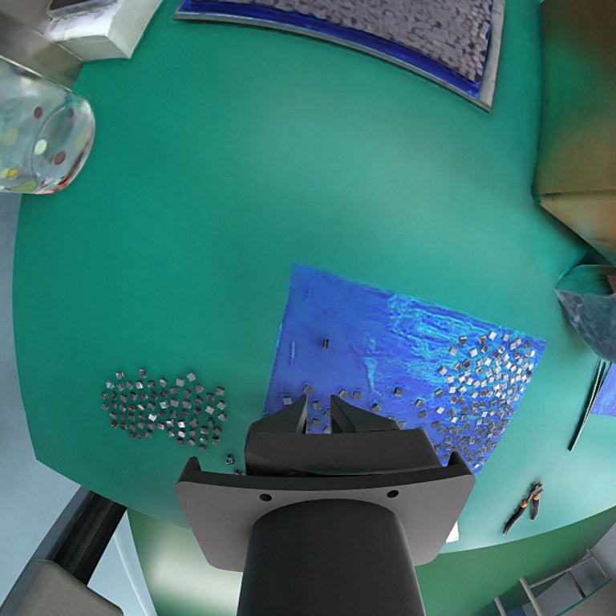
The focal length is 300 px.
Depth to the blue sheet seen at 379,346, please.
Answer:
The camera is 205 mm from the blue sheet seen at 379,346.
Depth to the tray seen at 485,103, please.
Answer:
The camera is 159 mm from the tray seen at 485,103.
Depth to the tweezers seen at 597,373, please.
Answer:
The camera is 218 mm from the tweezers seen at 597,373.
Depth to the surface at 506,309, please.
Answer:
The camera is 202 mm from the surface at 506,309.
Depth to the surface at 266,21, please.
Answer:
The camera is 142 mm from the surface at 266,21.
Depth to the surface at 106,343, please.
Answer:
The camera is 202 mm from the surface at 106,343.
